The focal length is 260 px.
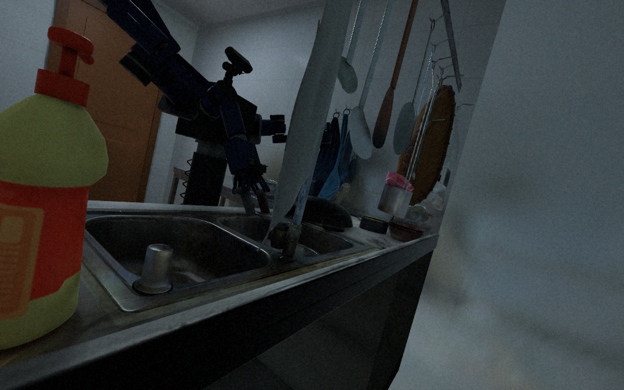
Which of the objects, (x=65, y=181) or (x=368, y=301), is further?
(x=368, y=301)

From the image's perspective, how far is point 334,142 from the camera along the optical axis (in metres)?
1.85

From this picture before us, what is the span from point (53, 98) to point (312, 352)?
1123 millimetres

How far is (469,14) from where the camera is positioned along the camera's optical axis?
1.48 m

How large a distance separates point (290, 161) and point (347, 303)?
822 mm

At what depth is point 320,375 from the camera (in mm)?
1017

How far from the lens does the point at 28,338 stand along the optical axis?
8.28 inches

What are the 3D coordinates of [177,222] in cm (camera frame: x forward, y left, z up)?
(70.4, 37.0, -7.6)

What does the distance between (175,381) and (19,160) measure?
211 mm

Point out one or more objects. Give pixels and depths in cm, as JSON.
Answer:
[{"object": "metal ladle", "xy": [343, 74], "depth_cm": 40.4}, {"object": "long hanging strip", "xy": [304, 132], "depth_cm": 31.4}, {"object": "metallic soap pump", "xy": [153, 272], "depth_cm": 32.7}, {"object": "large black wok", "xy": [329, 215], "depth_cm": 107.6}, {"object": "sink tap", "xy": [285, 243], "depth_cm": 56.3}, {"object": "metal utensil holder", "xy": [395, 207], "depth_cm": 78.4}]

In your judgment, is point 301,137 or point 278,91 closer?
point 301,137

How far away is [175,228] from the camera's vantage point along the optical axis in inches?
27.70

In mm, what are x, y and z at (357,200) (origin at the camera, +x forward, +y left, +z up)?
(1779, -315, -40)

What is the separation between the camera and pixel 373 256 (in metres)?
0.62

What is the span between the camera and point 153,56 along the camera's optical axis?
78.0 centimetres

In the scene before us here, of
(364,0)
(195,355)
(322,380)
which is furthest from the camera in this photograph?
(322,380)

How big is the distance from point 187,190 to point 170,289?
94.5 cm

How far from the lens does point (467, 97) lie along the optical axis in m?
1.46
